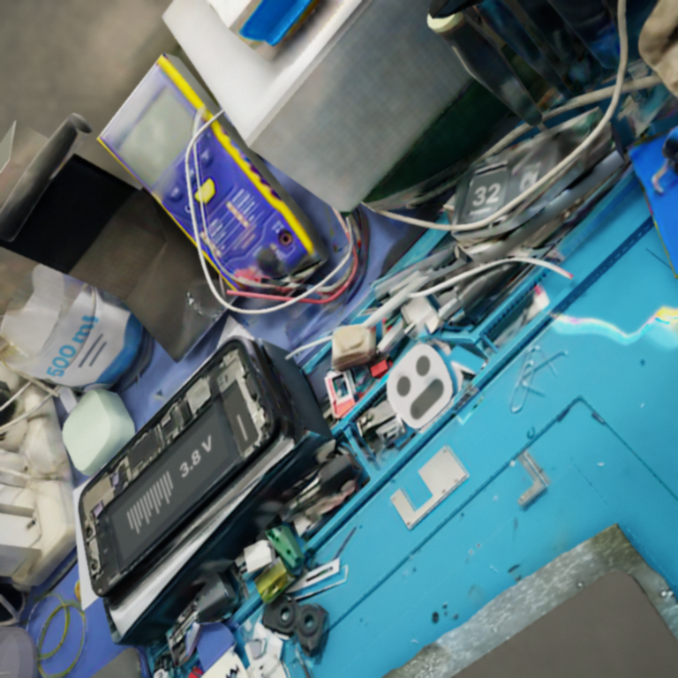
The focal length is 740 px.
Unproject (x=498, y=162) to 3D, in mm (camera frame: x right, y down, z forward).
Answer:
(76, -84, 353)

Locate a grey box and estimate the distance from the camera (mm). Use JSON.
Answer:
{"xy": [401, 68], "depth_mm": 322}

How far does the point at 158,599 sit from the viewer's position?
0.397 m

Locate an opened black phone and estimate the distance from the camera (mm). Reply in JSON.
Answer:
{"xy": [113, 523], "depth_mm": 421}

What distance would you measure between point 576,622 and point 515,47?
23.5 cm

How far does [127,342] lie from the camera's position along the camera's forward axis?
0.530m

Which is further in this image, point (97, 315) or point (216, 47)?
point (97, 315)

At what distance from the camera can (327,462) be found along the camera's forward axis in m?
0.379

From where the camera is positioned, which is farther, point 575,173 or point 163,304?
point 163,304

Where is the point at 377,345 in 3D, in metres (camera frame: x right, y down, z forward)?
(0.021, 0.004, 0.399)

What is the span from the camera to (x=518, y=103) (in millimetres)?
326

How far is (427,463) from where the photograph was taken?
353 millimetres

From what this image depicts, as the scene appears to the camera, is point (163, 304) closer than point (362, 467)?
No

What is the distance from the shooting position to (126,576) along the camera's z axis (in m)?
0.401

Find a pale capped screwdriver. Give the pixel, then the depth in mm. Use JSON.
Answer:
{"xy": [474, 56], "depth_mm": 297}

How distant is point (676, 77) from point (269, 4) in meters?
0.165

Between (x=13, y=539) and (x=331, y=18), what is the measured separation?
392mm

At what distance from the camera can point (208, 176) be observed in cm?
43.6

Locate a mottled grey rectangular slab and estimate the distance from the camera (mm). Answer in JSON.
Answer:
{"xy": [445, 649], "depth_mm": 310}

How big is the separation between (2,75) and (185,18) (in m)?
0.212

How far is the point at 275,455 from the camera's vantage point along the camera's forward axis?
0.374m
